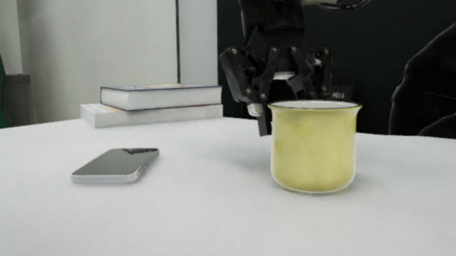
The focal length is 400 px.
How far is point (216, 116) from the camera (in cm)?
95.2
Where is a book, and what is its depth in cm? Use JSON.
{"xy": [144, 99], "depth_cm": 86.7}
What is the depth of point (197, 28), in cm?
151.2
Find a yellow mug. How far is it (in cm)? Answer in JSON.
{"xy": [313, 133], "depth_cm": 38.6}
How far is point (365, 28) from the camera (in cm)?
105.8
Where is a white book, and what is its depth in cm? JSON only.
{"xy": [114, 116], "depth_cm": 84.2}
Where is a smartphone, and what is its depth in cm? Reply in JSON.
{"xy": [112, 168], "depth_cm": 47.1}
